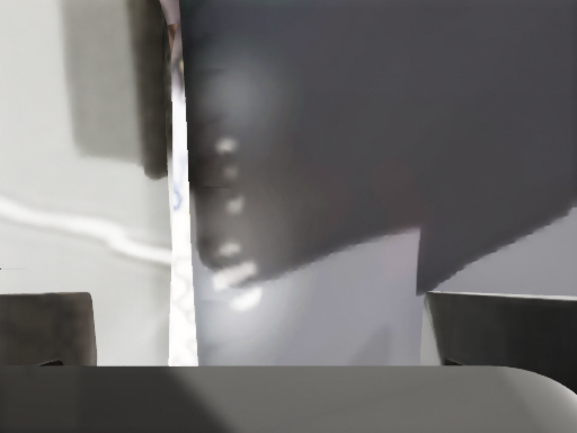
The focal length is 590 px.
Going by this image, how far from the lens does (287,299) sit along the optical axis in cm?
10.8

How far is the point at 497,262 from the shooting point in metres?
0.120

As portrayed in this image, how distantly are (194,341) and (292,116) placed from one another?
60 mm

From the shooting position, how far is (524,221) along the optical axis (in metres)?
0.118

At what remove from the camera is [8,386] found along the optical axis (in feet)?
0.077

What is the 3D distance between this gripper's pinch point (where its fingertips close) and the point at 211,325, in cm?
0.9

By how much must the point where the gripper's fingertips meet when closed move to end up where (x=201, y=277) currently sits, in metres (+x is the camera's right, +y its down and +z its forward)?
(-0.010, -0.009, 0.001)

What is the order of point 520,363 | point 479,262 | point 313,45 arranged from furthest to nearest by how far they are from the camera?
point 479,262, point 313,45, point 520,363

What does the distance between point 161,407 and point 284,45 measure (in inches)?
3.16

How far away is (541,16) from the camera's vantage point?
107 mm

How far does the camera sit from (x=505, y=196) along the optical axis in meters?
0.115

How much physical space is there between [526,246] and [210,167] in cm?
6.7

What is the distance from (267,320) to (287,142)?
0.032 metres

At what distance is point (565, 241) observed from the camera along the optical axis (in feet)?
0.403

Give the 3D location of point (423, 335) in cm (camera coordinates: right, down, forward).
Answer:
(2.4, 2.1, 10.4)

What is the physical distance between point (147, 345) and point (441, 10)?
0.105m

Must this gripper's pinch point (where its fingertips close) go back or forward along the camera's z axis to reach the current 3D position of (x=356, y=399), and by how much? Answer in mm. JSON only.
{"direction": "back", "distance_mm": 82}

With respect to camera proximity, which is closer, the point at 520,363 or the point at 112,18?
the point at 520,363

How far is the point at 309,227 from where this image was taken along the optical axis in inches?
4.13

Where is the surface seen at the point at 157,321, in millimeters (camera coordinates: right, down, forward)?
(-34, 27, 152)

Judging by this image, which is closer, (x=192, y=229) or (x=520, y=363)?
(x=520, y=363)

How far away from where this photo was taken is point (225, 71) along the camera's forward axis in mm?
94

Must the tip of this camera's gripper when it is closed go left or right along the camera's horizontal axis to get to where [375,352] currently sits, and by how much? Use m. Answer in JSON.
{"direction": "right", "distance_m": 0.023}

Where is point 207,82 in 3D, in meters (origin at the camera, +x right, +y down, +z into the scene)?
(-0.013, -0.021, 0.095)

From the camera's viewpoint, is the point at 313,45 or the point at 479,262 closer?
the point at 313,45

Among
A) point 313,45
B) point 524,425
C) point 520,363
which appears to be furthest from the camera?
point 313,45

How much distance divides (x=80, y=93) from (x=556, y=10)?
0.097 metres
